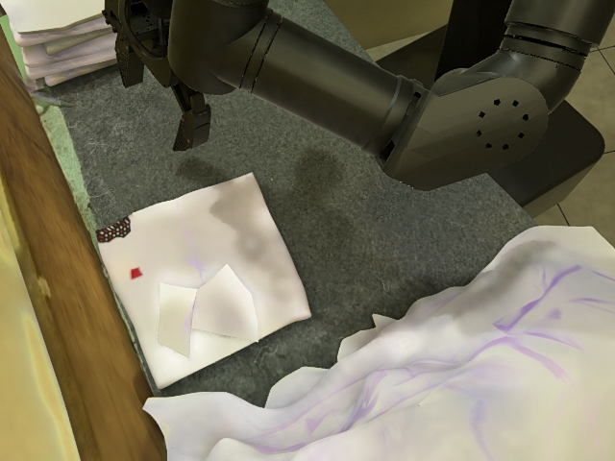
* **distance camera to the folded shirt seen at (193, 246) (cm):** 67.9
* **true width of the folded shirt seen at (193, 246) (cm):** 23.1
